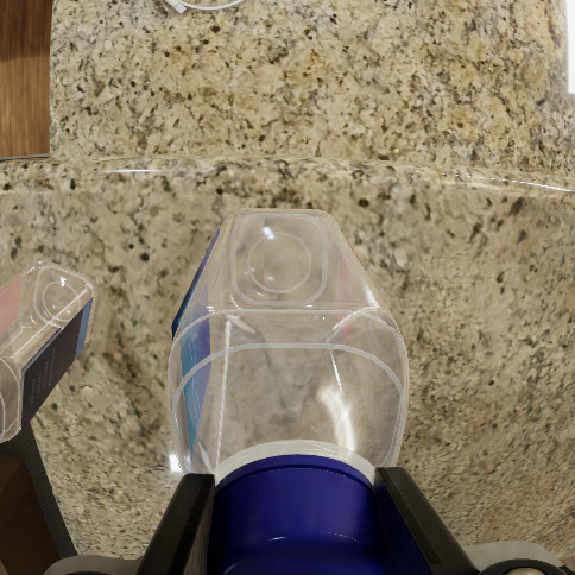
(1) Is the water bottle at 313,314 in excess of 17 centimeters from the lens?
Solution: No
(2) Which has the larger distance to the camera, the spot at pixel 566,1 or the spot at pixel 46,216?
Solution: spot at pixel 566,1
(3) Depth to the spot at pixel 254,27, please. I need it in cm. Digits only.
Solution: 34.6
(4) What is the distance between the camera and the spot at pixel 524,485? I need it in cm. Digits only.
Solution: 40.3
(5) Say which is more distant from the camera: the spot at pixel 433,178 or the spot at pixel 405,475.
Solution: spot at pixel 433,178
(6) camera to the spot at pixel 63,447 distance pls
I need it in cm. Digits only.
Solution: 35.5
